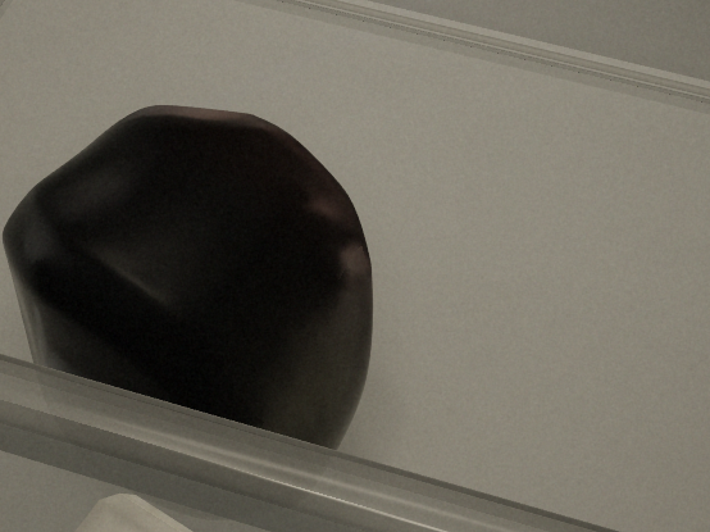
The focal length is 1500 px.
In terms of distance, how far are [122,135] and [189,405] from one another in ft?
0.151

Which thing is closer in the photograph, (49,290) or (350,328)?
(49,290)

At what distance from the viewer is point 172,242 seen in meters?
0.217

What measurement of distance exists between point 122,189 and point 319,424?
5.0cm

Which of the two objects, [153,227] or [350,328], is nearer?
[153,227]

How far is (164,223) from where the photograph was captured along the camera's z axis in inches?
8.62

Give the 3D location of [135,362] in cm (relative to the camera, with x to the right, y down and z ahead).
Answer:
(-3.2, 1.4, 21.6)

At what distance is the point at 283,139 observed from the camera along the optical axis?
23.6 centimetres

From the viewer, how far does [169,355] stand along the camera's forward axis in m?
0.214

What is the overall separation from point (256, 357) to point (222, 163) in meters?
0.030

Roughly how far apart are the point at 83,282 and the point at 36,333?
2.4cm

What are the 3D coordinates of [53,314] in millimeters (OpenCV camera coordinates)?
(-44, 7, 219)

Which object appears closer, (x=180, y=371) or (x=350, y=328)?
(x=180, y=371)

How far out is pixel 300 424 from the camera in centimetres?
23.5

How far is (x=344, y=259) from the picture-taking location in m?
0.235

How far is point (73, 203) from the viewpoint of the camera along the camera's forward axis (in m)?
0.221

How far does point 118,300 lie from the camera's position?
0.213 meters

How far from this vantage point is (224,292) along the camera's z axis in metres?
0.218

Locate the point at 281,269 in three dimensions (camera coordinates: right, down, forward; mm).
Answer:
(-11, 1, 226)
